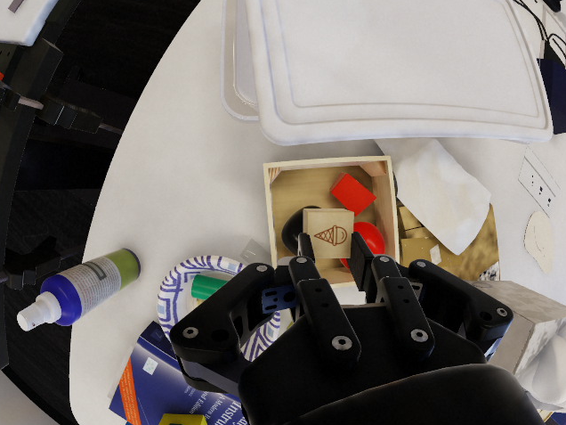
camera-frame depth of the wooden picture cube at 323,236 It's about 161 mm away.
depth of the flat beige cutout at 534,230 It's about 321 mm away.
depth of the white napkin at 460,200 It's about 253 mm away.
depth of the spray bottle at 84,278 It's about 201 mm away.
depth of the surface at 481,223 It's about 248 mm away.
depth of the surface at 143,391 It's about 278 mm away.
